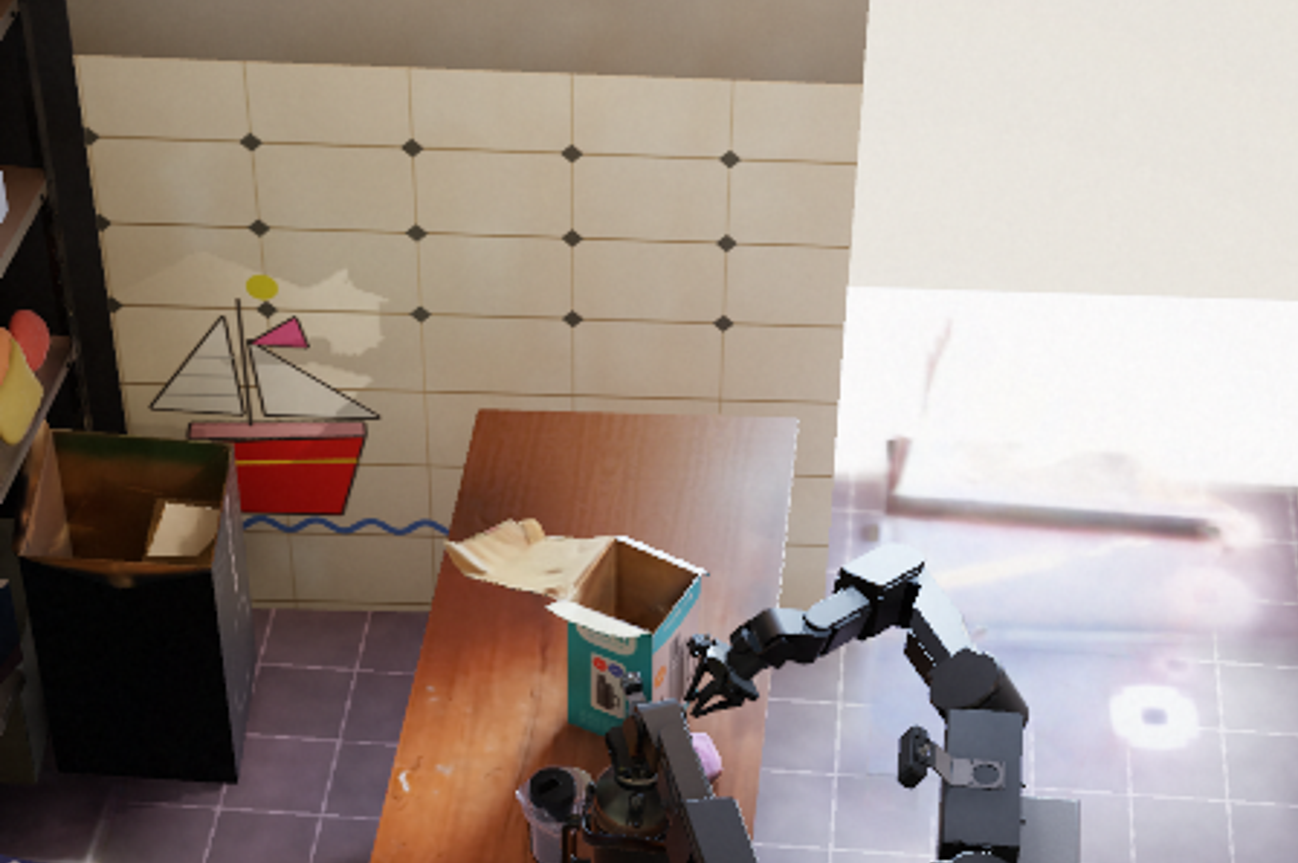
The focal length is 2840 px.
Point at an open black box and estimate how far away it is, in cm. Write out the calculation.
Position in the image: (134, 621)
Endpoints: (122, 775), (146, 437)
Size in the image = √((146 - 122)² + (775 - 437)²) = 339 px
Physical size ≈ 69.2 cm
Depth = focal length · physical size / size in the image = 2840 · 69.2 / 339 = 579.7 cm
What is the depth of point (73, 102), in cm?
526.4
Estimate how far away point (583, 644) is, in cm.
447.1
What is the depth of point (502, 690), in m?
4.650
